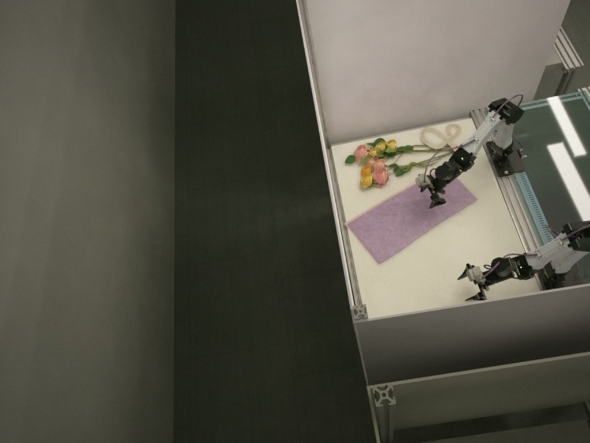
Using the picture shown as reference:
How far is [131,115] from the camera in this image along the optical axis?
2.903 metres

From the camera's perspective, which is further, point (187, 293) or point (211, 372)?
point (187, 293)

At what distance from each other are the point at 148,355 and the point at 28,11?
5.576 feet

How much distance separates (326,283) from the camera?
290.7cm

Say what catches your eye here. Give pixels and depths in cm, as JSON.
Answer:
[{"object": "flower spray", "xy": [379, 162], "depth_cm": 228.0}, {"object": "cream ribbon", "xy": [434, 130], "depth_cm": 237.7}]

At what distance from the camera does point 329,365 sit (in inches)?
105.23

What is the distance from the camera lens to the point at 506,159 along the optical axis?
2206 mm

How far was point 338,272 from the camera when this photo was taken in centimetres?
292.8

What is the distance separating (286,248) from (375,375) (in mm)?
1539

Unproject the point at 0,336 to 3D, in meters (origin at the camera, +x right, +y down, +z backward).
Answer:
(-0.928, 0.363, -1.511)

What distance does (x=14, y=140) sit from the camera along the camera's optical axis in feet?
5.783

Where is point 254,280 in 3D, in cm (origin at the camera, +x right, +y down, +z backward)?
(-25.1, 36.6, -299.9)

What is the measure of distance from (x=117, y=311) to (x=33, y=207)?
69.3 cm

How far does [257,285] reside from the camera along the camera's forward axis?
117.24 inches

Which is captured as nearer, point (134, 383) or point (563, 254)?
point (563, 254)

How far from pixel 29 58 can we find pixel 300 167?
1.813 metres

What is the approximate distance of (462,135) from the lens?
7.675 feet

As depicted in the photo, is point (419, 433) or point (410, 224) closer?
point (410, 224)
